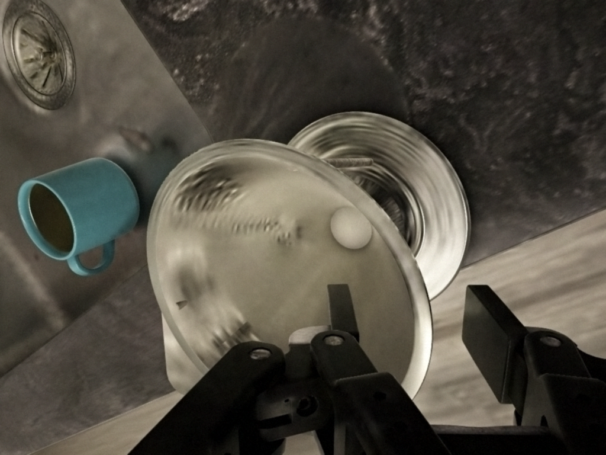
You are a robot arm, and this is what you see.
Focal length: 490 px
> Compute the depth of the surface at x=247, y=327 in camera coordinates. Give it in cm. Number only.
20.3
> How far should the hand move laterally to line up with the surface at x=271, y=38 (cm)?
left by 5.1
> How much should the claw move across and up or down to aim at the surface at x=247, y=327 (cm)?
left by 5.9 / down by 2.2
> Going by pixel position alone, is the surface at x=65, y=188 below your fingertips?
no
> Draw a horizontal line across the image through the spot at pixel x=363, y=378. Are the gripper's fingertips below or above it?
above
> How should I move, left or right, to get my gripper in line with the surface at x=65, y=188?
left
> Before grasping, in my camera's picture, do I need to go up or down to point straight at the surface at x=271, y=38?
up
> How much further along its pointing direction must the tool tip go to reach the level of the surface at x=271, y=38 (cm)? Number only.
8.2
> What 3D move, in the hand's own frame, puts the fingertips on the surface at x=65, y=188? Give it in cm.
left by 25.6 / down by 1.8 / forward by 28.5
